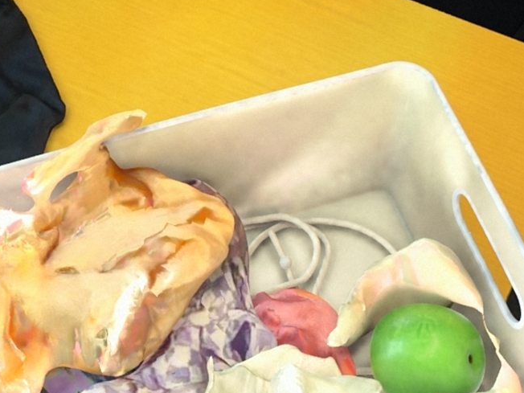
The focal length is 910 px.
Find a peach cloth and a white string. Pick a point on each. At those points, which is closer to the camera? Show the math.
Peach cloth: at (149, 244), depth: about 62.3 cm
White string: at (300, 223), depth: about 75.2 cm
Comparison: 62.3 < 75.2
Answer: peach cloth
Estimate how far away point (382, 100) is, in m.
0.692
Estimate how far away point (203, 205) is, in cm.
66.2
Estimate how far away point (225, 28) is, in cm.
89.8
